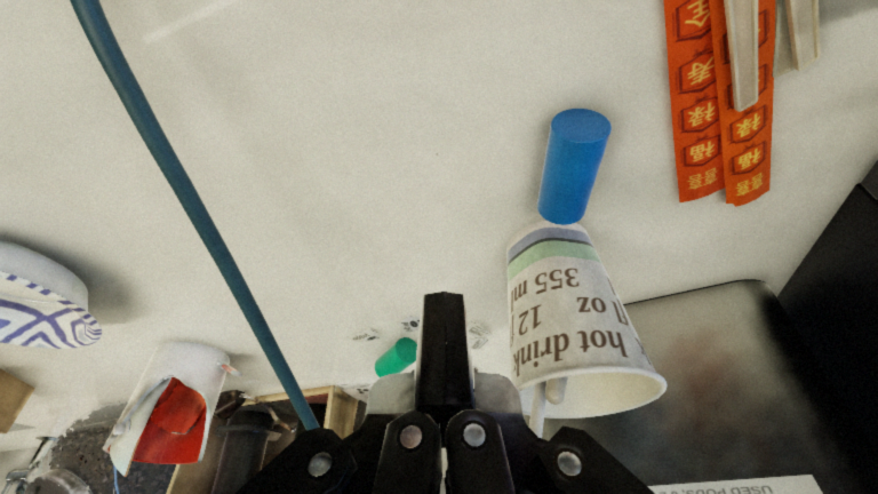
tool tip to the blue block located at x=576, y=181 ... 0.123 m
the spot at pixel x=600, y=224 left/right of gripper ... right
the red paper strip located at x=692, y=121 left/right from fingers ... right: 0.135 m
lateral correction for the dark blue tube located at x=93, y=14 ... left
the spot at pixel x=716, y=212 horizontal side vs hand ... right
